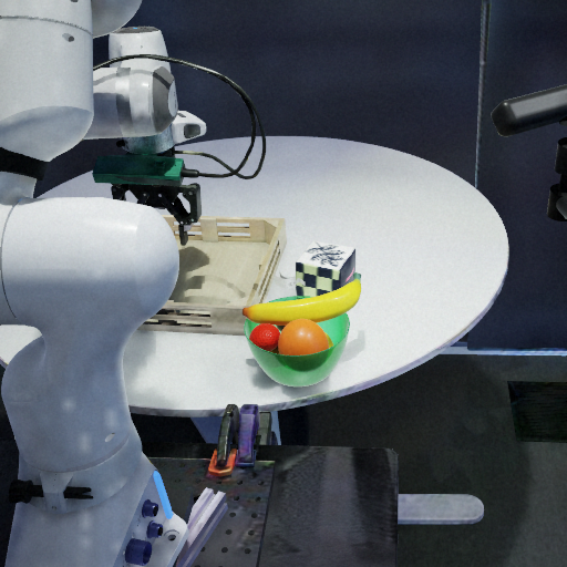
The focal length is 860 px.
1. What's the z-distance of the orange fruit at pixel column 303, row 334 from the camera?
Approx. 1.17 m
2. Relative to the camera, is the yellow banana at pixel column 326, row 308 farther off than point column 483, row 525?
No
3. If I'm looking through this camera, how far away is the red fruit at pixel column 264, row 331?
Approx. 1.19 m
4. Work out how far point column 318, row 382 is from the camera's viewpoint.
Approx. 1.24 m
